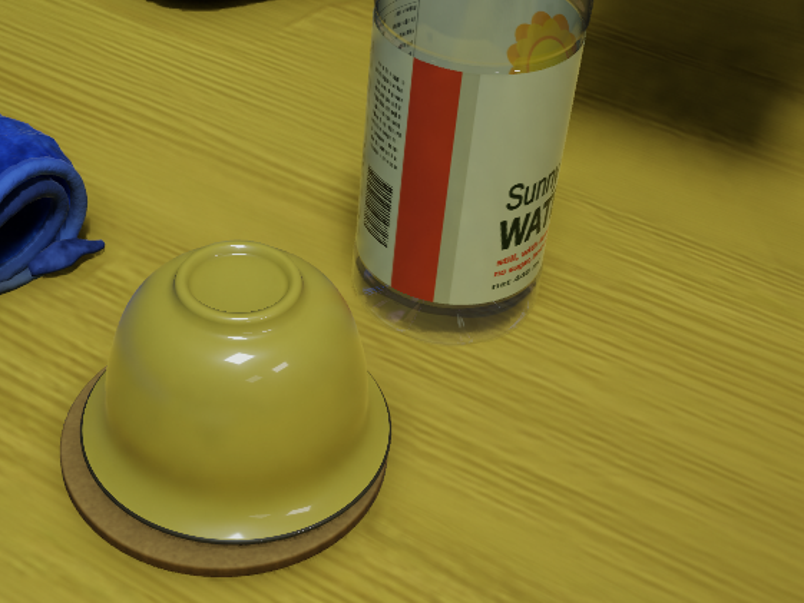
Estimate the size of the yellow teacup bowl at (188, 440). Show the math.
Physical span ≈ 8.1 cm
Edge pixels: (190, 539), (306, 262)
Span in the image = √((306 - 190)² + (539 - 262)²) = 300 px
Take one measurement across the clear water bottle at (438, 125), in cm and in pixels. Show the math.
Physical span ≈ 6.0 cm
Edge pixels: (365, 120), (565, 135)
Span in the image = √((565 - 365)² + (135 - 120)²) = 201 px
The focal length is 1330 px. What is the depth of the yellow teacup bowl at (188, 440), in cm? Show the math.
Distance from the camera = focal length × physical span / span in the image = 1330 × 8.1 / 300 = 35.9 cm
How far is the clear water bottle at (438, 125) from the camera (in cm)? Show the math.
Distance from the camera = focal length × physical span / span in the image = 1330 × 6.0 / 201 = 39.7 cm
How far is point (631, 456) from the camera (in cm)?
39.7
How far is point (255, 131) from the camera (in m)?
0.520
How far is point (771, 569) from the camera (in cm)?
36.7
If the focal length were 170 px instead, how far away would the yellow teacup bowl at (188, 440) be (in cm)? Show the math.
Distance from the camera = focal length × physical span / span in the image = 170 × 8.1 / 300 = 4.6 cm
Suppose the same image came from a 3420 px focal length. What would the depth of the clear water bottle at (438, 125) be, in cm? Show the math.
Distance from the camera = focal length × physical span / span in the image = 3420 × 6.0 / 201 = 102.1 cm
